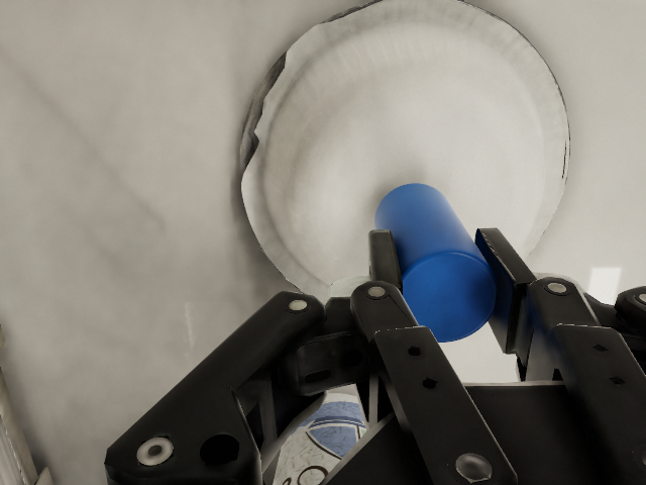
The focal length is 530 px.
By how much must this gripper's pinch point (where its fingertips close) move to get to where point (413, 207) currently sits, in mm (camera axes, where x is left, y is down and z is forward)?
(5, -17, 3)

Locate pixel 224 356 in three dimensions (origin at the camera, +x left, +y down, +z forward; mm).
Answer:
(19, 22, 104)

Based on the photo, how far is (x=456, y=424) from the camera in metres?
0.08

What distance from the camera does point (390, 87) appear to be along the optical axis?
197mm

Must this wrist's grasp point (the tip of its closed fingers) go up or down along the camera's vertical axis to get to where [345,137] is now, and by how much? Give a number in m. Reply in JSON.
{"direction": "up", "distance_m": 0.045}

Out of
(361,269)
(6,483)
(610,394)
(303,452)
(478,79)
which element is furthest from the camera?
(6,483)

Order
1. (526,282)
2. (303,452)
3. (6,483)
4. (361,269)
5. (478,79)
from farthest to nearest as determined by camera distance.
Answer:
(6,483), (303,452), (361,269), (478,79), (526,282)

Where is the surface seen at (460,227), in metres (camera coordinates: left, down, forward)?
(-0.042, -0.004, 0.164)

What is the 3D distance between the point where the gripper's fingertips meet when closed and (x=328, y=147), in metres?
0.06

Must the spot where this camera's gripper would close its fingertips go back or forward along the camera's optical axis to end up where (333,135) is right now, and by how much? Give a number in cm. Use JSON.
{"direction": "forward", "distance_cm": 3.1}

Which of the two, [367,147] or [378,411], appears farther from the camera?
[367,147]

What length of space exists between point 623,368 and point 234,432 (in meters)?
0.07

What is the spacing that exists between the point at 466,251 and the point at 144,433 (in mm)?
94

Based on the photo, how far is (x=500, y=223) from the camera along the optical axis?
218 mm

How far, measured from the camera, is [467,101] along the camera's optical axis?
19.8 cm

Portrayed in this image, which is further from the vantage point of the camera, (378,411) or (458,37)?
(458,37)

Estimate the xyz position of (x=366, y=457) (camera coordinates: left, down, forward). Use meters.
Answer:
(-0.007, 0.034, 0.085)

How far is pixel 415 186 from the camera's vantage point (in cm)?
19.4

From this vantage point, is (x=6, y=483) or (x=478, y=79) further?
(x=6, y=483)

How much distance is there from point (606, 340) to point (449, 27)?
159mm

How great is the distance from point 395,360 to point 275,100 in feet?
0.54

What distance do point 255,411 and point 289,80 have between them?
0.16 meters

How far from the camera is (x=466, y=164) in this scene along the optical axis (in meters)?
0.21

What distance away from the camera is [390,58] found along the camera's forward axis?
200 millimetres

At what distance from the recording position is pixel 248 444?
0.08 metres

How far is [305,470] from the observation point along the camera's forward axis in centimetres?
25.5
